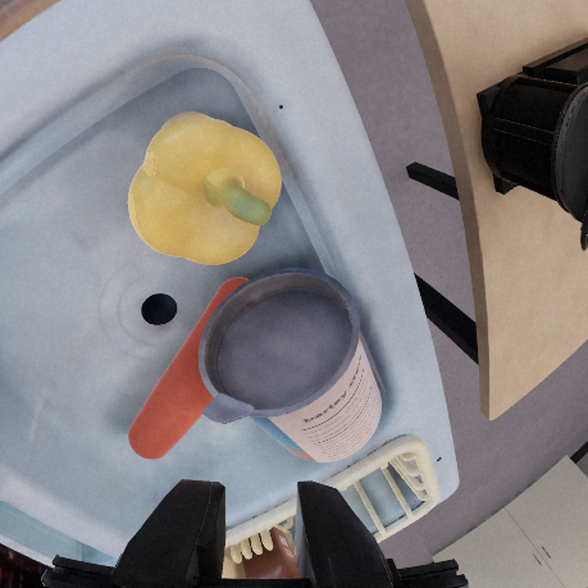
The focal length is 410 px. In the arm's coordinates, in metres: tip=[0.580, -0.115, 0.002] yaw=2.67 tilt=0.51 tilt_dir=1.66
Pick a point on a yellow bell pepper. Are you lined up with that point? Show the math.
Yellow bell pepper: pixel (176, 190)
Spot straight below the gripper: (212, 357)
Error right in the picture ≈ -0.011 m
Error up in the picture ≈ 0.084 m
Picture right, in the arm's axes = (cos(yaw), sin(yaw)) = (cos(2.67), sin(2.67)) = (-0.891, 0.454)
Picture up, in the arm's axes = (-sin(yaw), cos(yaw)) = (-0.454, -0.891)
Move = error right × picture right + error up × picture up = -0.011 × (-0.891, 0.454) + 0.084 × (-0.454, -0.891) = (-0.028, -0.080) m
New position = tip + move = (0.580, -0.115) + (-0.028, -0.080) = (0.552, -0.195) m
Distance to move = √((-0.028)² + (-0.080)²) = 0.085 m
Lined up (within 0.02 m)? 0.085 ≥ 0.02, so no
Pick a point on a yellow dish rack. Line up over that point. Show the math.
Yellow dish rack: pixel (396, 451)
Spot straight below the gripper: (212, 357)
Error right in the picture ≈ 0.089 m
Error up in the picture ≈ -0.061 m
Picture right, in the arm's axes = (cos(yaw), sin(yaw)) = (cos(2.67), sin(2.67)) = (-0.891, 0.454)
Picture up, in the arm's axes = (-sin(yaw), cos(yaw)) = (-0.454, -0.891)
Move = error right × picture right + error up × picture up = 0.089 × (-0.891, 0.454) + (-0.061) × (-0.454, -0.891) = (-0.052, 0.095) m
New position = tip + move = (0.580, -0.115) + (-0.052, 0.095) = (0.528, -0.020) m
Distance to move = √((-0.052)² + 0.095²) = 0.108 m
Lined up before moving (within 0.02 m)? 0.108 ≥ 0.02, so no
